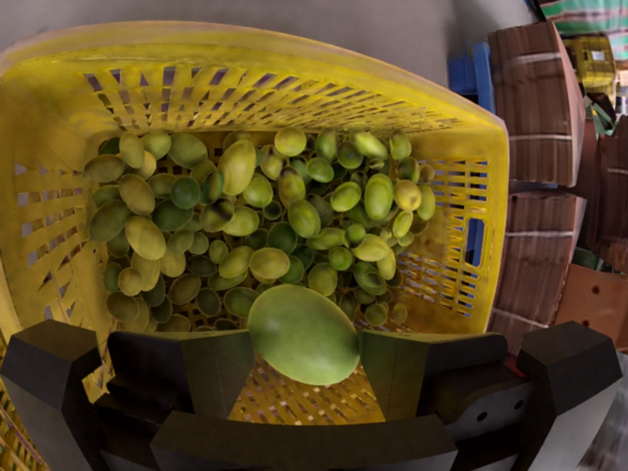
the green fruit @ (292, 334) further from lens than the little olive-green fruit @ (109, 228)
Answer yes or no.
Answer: no
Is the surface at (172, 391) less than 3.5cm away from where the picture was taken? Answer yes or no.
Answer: no
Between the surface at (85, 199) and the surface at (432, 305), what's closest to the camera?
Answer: surface at (85, 199)
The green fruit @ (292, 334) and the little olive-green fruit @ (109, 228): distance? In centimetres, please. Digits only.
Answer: 22.1
